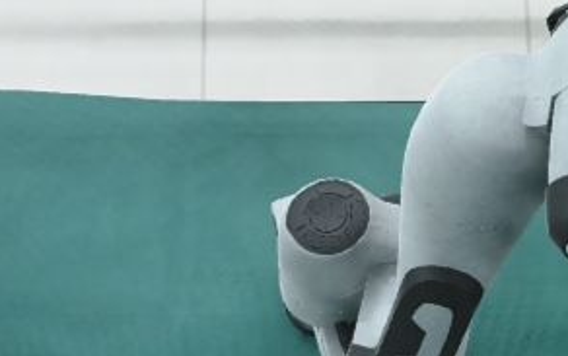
estimated depth of point (358, 335) (cm): 146
closer to viewer point (24, 32) vs point (343, 158): point (343, 158)
Euclidean point (370, 115)–point (358, 335) (cm): 41
depth of point (504, 242) (cm): 127
point (370, 115)/point (331, 96) farther from lens: point (331, 96)
distance from point (24, 32) to point (306, 20) (cm): 43
distance camera to point (306, 20) (cm): 269
distance from point (331, 96) to point (504, 242) (cm): 138
